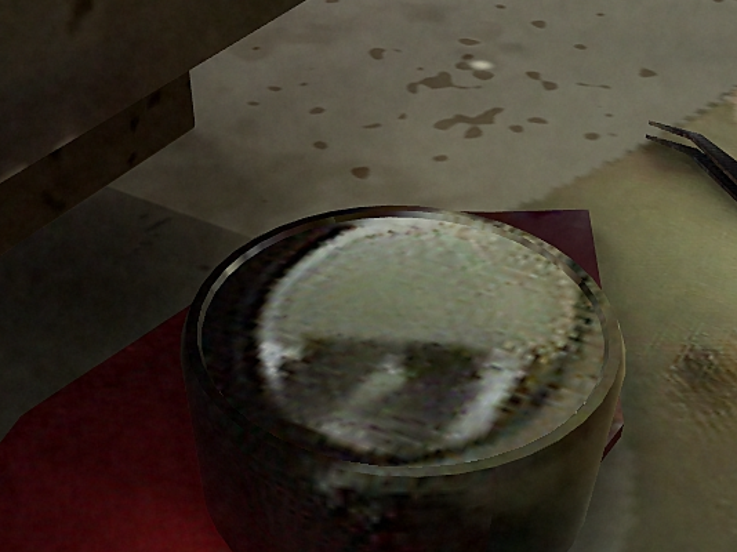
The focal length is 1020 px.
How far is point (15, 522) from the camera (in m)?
0.15
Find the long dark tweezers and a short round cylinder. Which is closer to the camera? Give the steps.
Long dark tweezers: at (732, 175), depth ≈ 21.2 cm
Short round cylinder: at (436, 436), depth ≈ 12.3 cm
Depths: 12.3 < 21.2
Closer to the camera: short round cylinder
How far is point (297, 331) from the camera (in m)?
0.14
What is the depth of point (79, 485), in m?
0.15
